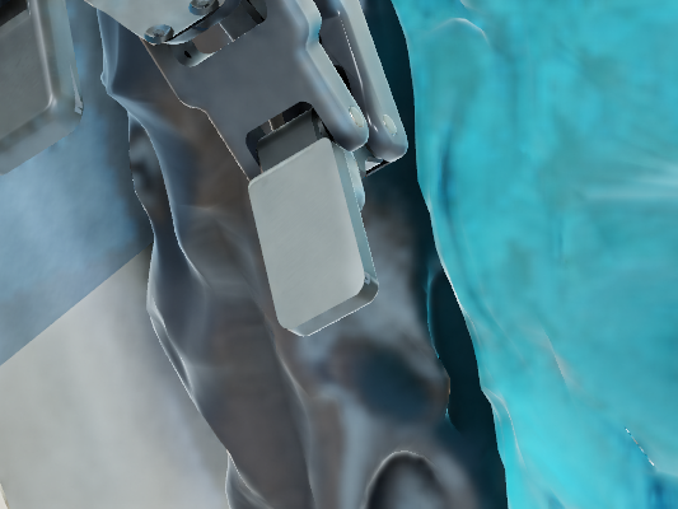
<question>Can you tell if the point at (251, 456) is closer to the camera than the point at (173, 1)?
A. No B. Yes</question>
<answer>A</answer>
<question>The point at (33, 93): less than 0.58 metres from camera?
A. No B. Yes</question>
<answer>B</answer>
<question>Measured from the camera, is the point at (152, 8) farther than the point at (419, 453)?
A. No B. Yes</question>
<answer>A</answer>
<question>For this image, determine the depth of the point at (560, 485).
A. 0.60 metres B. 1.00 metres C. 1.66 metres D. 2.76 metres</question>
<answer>B</answer>
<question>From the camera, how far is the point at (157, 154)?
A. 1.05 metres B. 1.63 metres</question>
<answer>A</answer>
